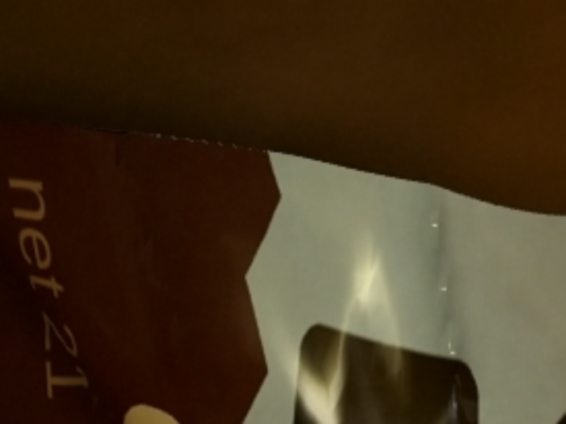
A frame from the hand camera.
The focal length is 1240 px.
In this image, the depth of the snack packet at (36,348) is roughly 4.2 in.
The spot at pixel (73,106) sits 4.2 in from the camera.
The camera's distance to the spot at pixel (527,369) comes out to 3.7 in.
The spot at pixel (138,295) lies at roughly 3.9 in from the camera.
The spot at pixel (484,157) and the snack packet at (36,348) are 1.8 in apart.
